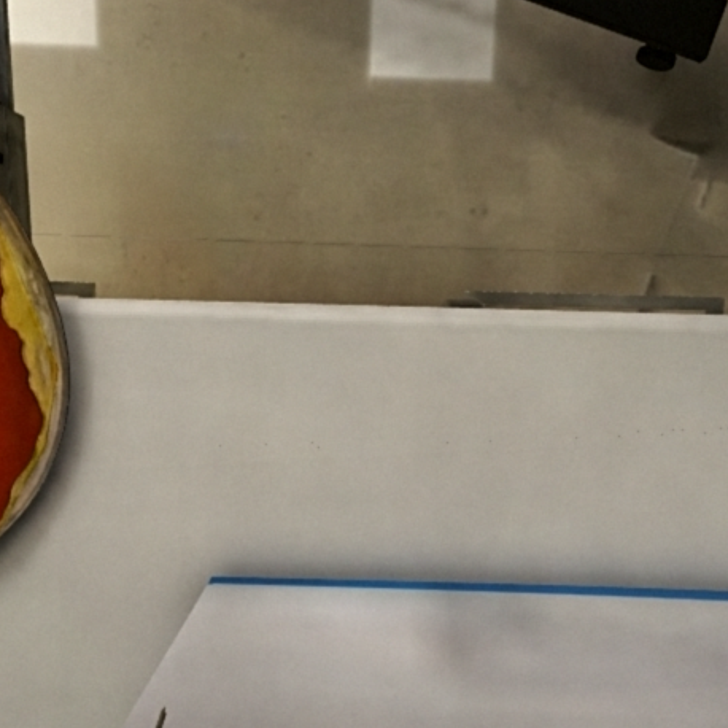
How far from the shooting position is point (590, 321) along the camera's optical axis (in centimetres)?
22.9

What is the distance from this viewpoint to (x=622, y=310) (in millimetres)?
1081

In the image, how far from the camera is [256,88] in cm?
106.8

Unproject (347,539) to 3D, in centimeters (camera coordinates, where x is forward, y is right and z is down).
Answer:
(23.6, -0.5, 5.4)

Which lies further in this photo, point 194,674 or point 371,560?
point 371,560

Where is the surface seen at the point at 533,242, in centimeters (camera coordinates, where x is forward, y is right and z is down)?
(107.6, 22.8, -15.9)

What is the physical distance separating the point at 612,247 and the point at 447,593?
3.053 ft

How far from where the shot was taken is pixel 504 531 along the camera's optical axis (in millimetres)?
234

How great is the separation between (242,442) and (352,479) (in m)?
0.03

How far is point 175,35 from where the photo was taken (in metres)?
1.06

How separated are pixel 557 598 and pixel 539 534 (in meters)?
0.02

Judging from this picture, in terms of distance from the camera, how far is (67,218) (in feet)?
3.56

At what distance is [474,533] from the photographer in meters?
0.23

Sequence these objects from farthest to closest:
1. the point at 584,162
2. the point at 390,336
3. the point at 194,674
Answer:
the point at 584,162, the point at 390,336, the point at 194,674

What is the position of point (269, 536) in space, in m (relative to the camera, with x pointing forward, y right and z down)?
(0.236, -0.029, 0.053)

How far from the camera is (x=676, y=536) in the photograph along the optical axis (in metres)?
0.23

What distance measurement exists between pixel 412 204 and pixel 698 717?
960 mm

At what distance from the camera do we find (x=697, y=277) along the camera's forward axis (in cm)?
107.6

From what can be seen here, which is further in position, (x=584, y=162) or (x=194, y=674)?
(x=584, y=162)

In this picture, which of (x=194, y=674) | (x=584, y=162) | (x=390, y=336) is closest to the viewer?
(x=194, y=674)

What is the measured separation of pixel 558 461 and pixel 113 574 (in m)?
0.14

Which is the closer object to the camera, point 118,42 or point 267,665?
point 267,665

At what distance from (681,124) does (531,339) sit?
0.96m
